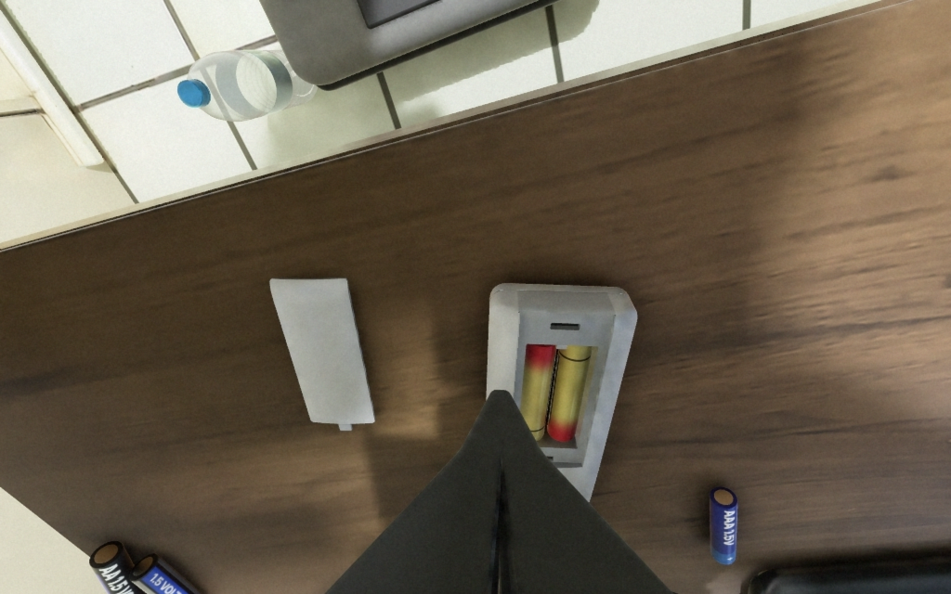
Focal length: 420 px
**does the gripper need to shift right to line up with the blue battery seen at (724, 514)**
yes

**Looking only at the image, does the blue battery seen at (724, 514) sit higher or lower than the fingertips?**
lower

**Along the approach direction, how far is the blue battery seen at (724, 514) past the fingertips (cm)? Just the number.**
3.1

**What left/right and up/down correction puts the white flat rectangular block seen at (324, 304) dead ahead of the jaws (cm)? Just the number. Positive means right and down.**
(-5.9, -1.0)

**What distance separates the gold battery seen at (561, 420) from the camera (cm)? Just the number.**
14.6

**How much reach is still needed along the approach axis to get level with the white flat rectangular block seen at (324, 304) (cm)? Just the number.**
3.5

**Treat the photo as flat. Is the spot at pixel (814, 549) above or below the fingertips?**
below

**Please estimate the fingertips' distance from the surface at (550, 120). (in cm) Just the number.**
7.8

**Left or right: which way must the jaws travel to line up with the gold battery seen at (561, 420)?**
right

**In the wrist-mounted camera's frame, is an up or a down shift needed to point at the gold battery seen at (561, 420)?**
down

